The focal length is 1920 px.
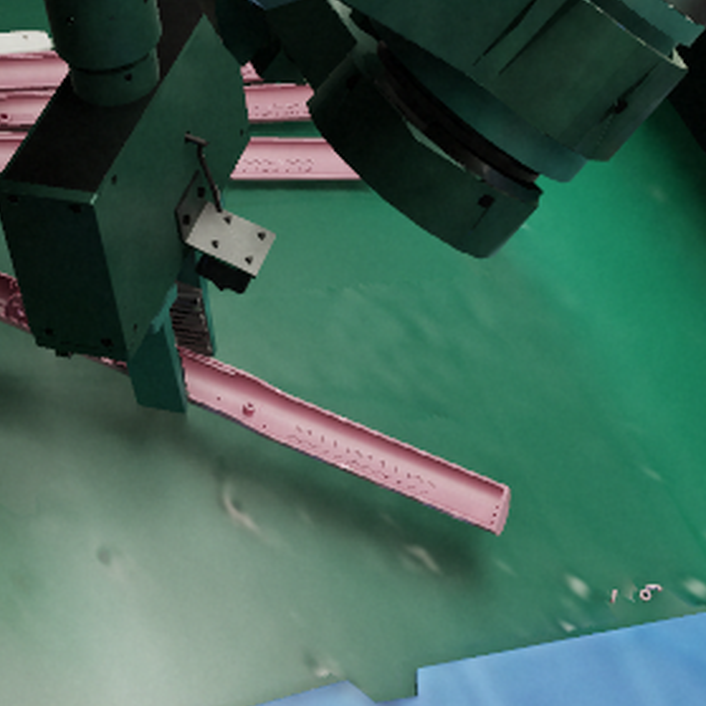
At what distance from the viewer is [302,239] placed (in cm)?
103.6

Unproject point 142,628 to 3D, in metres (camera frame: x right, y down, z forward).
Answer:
(-0.093, 0.123, 0.855)

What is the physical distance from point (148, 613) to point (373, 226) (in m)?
0.289

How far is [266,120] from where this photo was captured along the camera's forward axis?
107.6cm

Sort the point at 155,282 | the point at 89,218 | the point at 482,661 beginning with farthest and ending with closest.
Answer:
the point at 482,661 → the point at 155,282 → the point at 89,218

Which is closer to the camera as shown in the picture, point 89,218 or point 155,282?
point 89,218

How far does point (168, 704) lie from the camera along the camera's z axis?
2.736 feet

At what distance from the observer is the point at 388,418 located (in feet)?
3.181

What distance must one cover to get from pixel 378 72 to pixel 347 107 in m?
0.017

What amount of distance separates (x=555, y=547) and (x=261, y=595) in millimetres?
154

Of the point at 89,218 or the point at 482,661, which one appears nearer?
the point at 89,218

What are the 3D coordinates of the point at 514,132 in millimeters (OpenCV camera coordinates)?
(39, -53, 459)

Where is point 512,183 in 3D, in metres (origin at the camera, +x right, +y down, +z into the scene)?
(0.039, -0.042, 0.472)

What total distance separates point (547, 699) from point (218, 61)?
0.323 metres

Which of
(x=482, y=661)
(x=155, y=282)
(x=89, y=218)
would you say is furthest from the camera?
(x=482, y=661)

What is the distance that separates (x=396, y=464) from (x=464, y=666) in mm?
99

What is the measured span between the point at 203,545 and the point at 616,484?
22.2 centimetres

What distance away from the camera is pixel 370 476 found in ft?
2.926

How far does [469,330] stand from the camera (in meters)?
1.024

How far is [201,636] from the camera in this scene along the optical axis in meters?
0.860

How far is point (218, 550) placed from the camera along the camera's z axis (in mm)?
892

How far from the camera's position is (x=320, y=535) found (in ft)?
2.994
